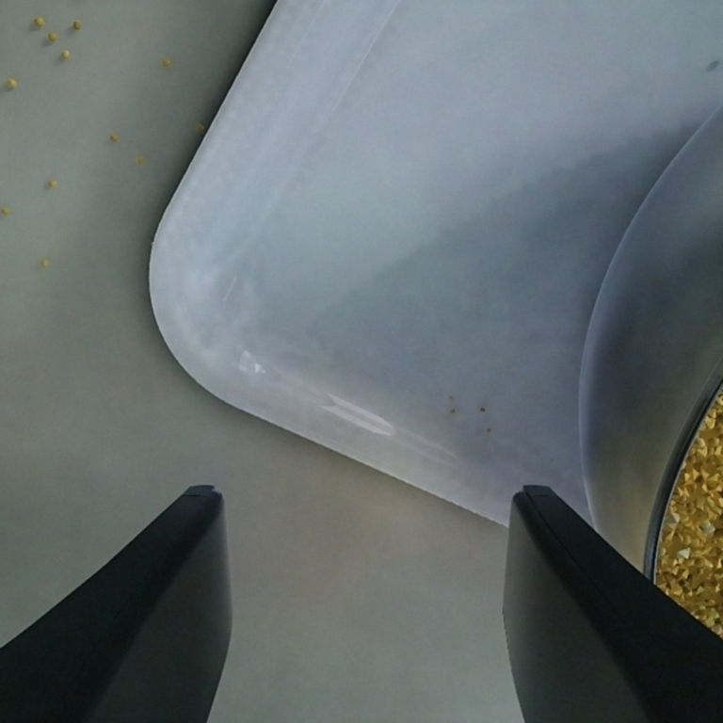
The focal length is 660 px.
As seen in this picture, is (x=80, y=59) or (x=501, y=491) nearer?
(x=80, y=59)

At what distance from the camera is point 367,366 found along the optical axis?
0.160m

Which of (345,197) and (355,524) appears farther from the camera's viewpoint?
(355,524)

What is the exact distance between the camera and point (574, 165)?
0.461 ft

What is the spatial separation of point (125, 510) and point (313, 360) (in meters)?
0.070

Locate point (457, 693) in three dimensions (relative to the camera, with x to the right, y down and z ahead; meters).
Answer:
(0.035, 0.121, 0.242)

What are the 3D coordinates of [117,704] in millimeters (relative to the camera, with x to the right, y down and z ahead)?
(-20, 28, 54)

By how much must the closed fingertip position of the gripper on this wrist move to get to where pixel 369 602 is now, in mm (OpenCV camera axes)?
(2, 52, 118)

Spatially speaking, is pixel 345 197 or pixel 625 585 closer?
pixel 625 585

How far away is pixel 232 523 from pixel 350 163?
10.5 centimetres

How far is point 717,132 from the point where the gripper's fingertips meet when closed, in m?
0.078

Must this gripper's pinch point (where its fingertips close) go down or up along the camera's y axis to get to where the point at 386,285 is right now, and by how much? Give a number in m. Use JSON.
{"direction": "up", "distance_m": 0.042}

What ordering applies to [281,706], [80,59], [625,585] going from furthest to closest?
[281,706]
[80,59]
[625,585]

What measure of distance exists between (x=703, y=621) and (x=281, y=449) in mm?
103

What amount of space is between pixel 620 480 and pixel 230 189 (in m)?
0.085

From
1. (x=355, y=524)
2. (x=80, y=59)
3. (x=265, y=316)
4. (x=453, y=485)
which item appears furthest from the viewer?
(x=355, y=524)

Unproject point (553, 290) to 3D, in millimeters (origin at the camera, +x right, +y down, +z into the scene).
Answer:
(45, -17, 156)

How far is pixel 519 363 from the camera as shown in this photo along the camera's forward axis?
16.5 centimetres

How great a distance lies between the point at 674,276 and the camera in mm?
90

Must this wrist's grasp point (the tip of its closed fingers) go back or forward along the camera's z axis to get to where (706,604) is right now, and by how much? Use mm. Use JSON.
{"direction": "forward", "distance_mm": 36}

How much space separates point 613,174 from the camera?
0.468ft

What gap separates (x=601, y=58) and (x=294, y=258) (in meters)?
0.073

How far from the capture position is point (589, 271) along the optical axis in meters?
0.154

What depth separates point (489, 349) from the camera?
0.162 m

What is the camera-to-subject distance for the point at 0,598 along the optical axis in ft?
0.618

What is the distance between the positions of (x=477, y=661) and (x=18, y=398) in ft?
0.571

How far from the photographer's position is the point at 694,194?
0.092 m
